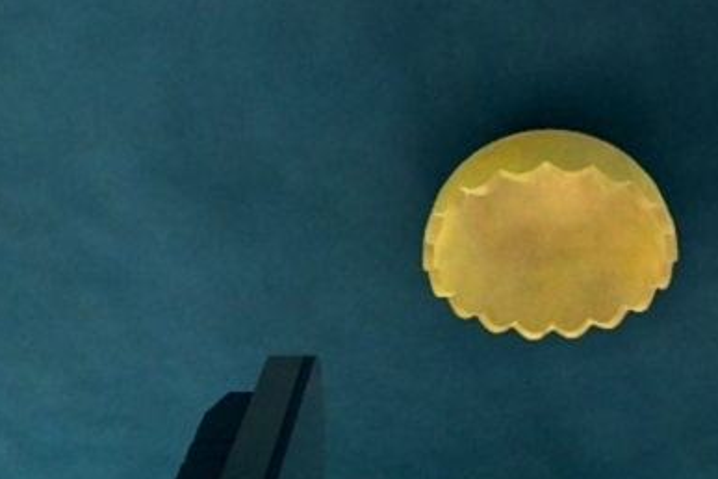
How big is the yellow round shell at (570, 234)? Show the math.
Actual size ≈ 4.6 cm
Edge pixels: (425, 234), (674, 234)
Size in the image = 674 - 425 = 249 px
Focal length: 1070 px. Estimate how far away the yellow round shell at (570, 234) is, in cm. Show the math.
Depth = focal length × actual size / size in the image = 1070 × 4.6 / 249 = 19.8 cm
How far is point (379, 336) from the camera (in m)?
0.24
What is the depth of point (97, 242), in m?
0.22
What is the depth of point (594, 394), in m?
0.26
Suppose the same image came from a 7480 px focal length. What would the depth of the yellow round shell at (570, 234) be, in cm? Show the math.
Depth = focal length × actual size / size in the image = 7480 × 4.6 / 249 = 138.2 cm
